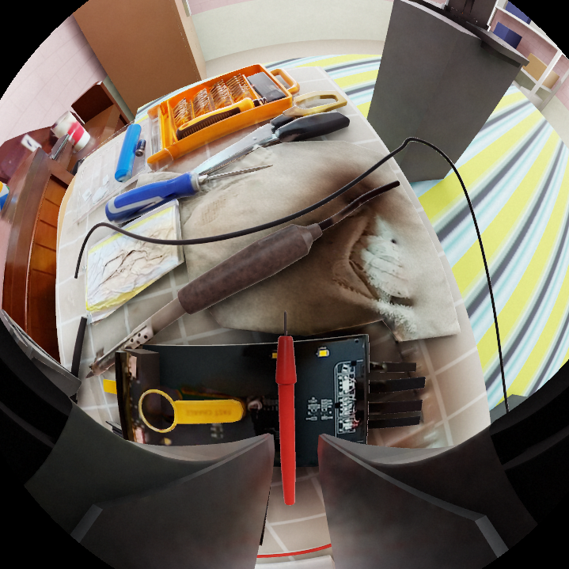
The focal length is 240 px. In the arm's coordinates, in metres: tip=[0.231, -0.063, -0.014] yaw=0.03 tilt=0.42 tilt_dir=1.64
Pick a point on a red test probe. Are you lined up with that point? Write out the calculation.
Red test probe: at (283, 364)
Where the gripper would land: (297, 421)
Gap right in the image: about -0.006 m
Gap up in the image: about 0.031 m
Image right, in the arm's axes = (cos(yaw), sin(yaw)) = (cos(0.03), sin(0.03)) = (1.000, 0.030)
Image up, in the arm's axes = (-sin(yaw), cos(yaw)) = (-0.030, 1.000)
Move = gap right * image right + gap up * image up = -0.006 * (1.000, 0.030) + 0.031 * (-0.030, 1.000) = (-0.007, 0.031) m
New position = tip + move = (0.231, -0.063) + (-0.007, 0.031) = (0.224, -0.032) m
Distance to move = sqrt((-0.007)^2 + 0.031^2) = 0.032 m
Lined up (within 0.02 m)? 0.032 >= 0.02, so no
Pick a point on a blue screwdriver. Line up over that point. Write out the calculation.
Blue screwdriver: at (125, 202)
Where the gripper would land: (297, 421)
Gap right in the image: about -0.128 m
Gap up in the image: about 0.133 m
Image right, in the arm's axes = (cos(yaw), sin(yaw)) = (cos(0.03), sin(0.03)) = (1.000, 0.030)
Image up, in the arm's axes = (-sin(yaw), cos(yaw)) = (-0.030, 1.000)
Move = gap right * image right + gap up * image up = -0.128 * (1.000, 0.030) + 0.133 * (-0.030, 1.000) = (-0.132, 0.129) m
New position = tip + move = (0.231, -0.063) + (-0.132, 0.129) = (0.099, 0.066) m
Distance to move = sqrt((-0.132)^2 + 0.129^2) = 0.185 m
Lined up to begin with (within 0.02 m)? 0.185 >= 0.02, so no
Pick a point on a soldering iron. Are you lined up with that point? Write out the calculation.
Soldering iron: at (255, 262)
Where the gripper would land: (297, 421)
Gap right in the image: about -0.022 m
Gap up in the image: about 0.084 m
Image right, in the arm's axes = (cos(yaw), sin(yaw)) = (cos(0.03), sin(0.03)) = (1.000, 0.030)
Image up, in the arm's axes = (-sin(yaw), cos(yaw)) = (-0.030, 1.000)
Move = gap right * image right + gap up * image up = -0.022 * (1.000, 0.030) + 0.084 * (-0.030, 1.000) = (-0.025, 0.083) m
New position = tip + move = (0.231, -0.063) + (-0.025, 0.083) = (0.206, 0.020) m
Distance to move = sqrt((-0.025)^2 + 0.083^2) = 0.087 m
Lined up (within 0.02 m)? 0.087 >= 0.02, so no
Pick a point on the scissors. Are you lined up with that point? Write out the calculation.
Scissors: at (318, 116)
Where the gripper would land: (297, 421)
Gap right in the image: about 0.017 m
Gap up in the image: about 0.214 m
Image right, in the arm's axes = (cos(yaw), sin(yaw)) = (cos(0.03), sin(0.03)) = (1.000, 0.030)
Image up, in the arm's axes = (-sin(yaw), cos(yaw)) = (-0.030, 1.000)
Move = gap right * image right + gap up * image up = 0.017 * (1.000, 0.030) + 0.214 * (-0.030, 1.000) = (0.011, 0.215) m
New position = tip + move = (0.231, -0.063) + (0.011, 0.215) = (0.242, 0.152) m
Distance to move = sqrt(0.011^2 + 0.215^2) = 0.215 m
Lined up (within 0.02 m)? 0.215 >= 0.02, so no
